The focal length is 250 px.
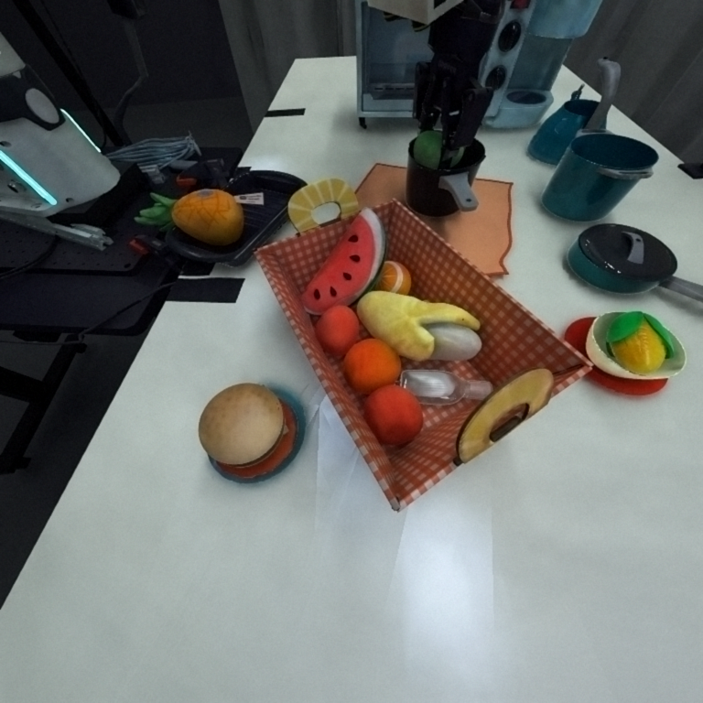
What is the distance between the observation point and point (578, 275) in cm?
34.9

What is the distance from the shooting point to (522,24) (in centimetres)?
45.7

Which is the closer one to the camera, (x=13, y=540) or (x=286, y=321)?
(x=286, y=321)

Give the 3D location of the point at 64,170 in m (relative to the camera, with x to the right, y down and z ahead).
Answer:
(-0.453, -0.285, 0.396)

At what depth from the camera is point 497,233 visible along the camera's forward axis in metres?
0.408

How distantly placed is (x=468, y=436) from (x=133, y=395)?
1.167 feet

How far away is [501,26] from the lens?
18.17 inches

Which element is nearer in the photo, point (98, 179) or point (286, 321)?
point (286, 321)

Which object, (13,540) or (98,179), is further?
(13,540)

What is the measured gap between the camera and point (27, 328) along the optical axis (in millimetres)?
379

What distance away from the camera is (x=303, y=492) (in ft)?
0.778

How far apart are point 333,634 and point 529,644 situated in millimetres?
143

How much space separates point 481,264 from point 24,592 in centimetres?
59.7

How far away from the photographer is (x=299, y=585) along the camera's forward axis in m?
0.204

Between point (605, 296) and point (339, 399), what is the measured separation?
400 millimetres

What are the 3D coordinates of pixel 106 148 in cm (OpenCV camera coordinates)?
(-63.9, -52.9, 65.6)

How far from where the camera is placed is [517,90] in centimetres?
60.5

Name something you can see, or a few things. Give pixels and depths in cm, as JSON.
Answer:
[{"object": "teal pot", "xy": [604, 173], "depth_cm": 34.8}, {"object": "red watermelon slice toy", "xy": [321, 294], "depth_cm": 29.0}, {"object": "teal frying pan", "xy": [579, 258], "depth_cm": 34.2}, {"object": "yellow banana plush toy", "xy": [408, 329], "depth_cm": 24.2}, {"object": "orange pineapple toy", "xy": [207, 220], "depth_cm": 35.7}]
